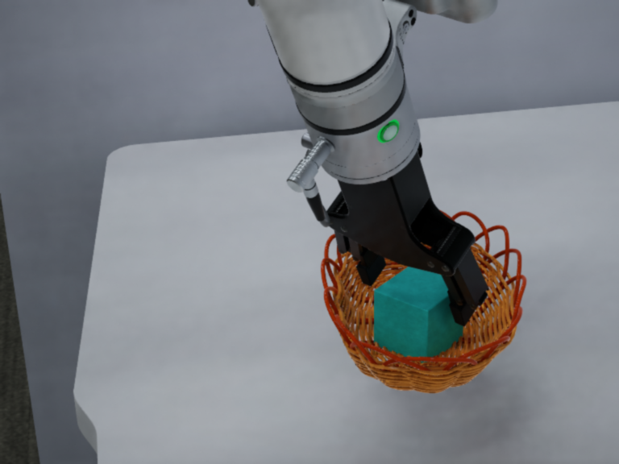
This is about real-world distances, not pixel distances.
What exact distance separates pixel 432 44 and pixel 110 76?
0.30 meters

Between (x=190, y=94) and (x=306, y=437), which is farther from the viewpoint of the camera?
(x=190, y=94)

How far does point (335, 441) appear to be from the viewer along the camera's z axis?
0.99 m

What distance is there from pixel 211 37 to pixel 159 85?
0.217 ft

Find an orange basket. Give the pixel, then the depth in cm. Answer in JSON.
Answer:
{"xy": [435, 370], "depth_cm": 88.4}

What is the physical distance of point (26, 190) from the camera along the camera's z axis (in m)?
1.44

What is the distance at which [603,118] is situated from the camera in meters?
1.41

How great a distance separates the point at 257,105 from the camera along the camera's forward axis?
56.51 inches

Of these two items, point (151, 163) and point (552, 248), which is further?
point (151, 163)

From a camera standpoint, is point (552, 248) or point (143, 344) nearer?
point (143, 344)

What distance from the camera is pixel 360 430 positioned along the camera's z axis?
3.275ft

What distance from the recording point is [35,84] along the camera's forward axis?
4.565 feet

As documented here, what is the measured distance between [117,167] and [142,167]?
22 millimetres

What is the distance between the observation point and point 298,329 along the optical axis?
111.0cm

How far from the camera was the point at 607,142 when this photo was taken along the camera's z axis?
136.6cm

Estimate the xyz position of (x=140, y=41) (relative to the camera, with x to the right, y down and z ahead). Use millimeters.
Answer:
(-152, -171, 1389)

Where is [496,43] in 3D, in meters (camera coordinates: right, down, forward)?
(0.175, -0.177, 1.445)

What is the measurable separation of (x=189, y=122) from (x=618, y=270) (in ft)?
1.49
